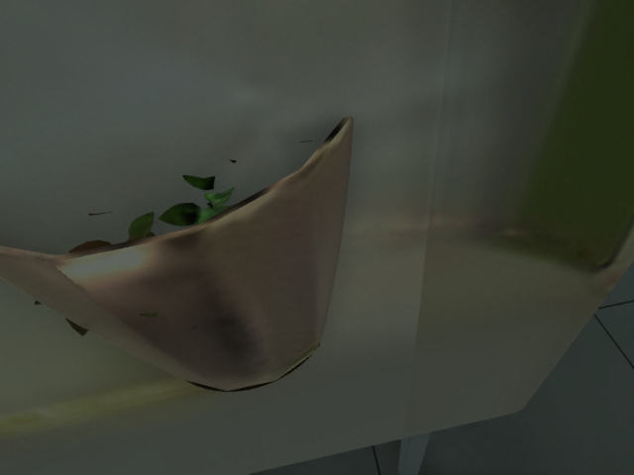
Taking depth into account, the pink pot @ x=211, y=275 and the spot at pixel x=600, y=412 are 1.020 metres apart.
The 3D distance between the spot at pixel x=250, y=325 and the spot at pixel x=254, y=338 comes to 0.012 metres.
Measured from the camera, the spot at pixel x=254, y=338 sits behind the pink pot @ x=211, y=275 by 0.037 metres.
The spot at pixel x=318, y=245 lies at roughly 0.125 metres from the camera.
